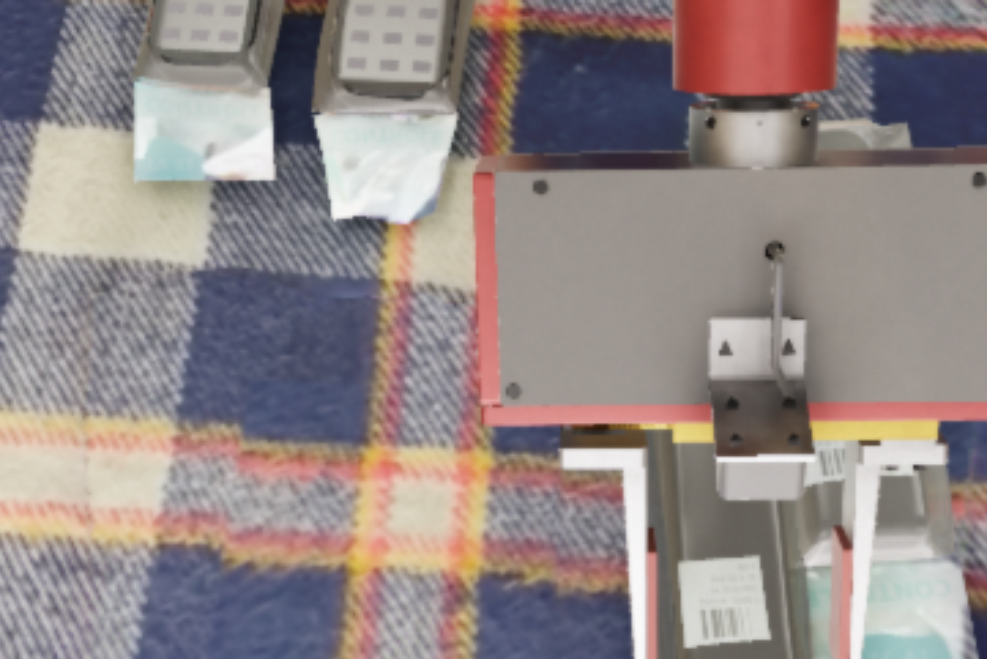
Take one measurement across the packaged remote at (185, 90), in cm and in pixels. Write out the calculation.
Actual size ≈ 5.2 cm
Edge pixels: (133, 90), (269, 90)
Apparent size = 269 − 133 = 136 px
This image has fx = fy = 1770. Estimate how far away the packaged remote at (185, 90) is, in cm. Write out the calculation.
Depth = focal length × actual size / apparent size = 1770 × 5.2 / 136 = 67.7 cm
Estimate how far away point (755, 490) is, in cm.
49.4
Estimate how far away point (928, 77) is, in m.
0.683
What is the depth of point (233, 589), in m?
0.610
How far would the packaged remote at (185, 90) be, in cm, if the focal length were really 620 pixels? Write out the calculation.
Depth = focal length × actual size / apparent size = 620 × 5.2 / 136 = 23.7 cm
